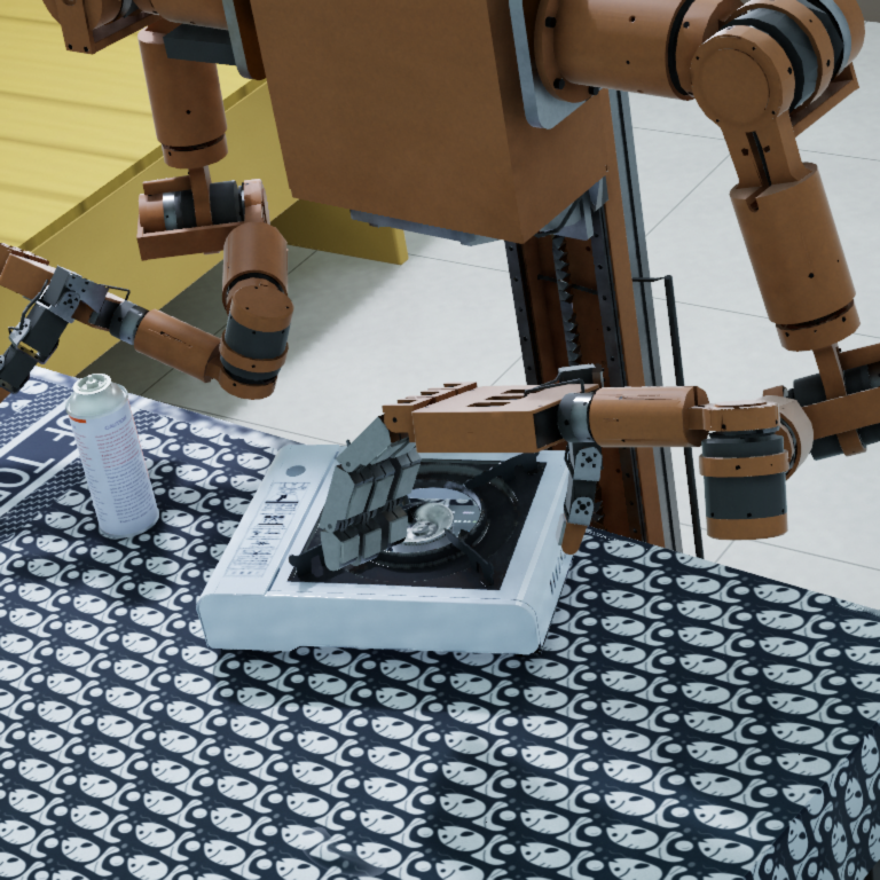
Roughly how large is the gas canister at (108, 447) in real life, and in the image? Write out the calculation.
Real size ≈ 18.6 cm
Edges: (89, 374), (132, 536)
Size in pixels = √((132 - 89)² + (536 - 374)²) = 168 px
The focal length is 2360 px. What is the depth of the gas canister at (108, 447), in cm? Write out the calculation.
Distance = focal length × real size / size in pixels = 2360 × 18.6 / 168 = 261.3 cm
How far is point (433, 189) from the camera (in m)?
2.343
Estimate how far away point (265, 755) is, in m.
2.177
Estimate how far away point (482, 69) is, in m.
2.220
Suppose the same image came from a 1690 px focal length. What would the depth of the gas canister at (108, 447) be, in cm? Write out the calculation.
Distance = focal length × real size / size in pixels = 1690 × 18.6 / 168 = 187.1 cm
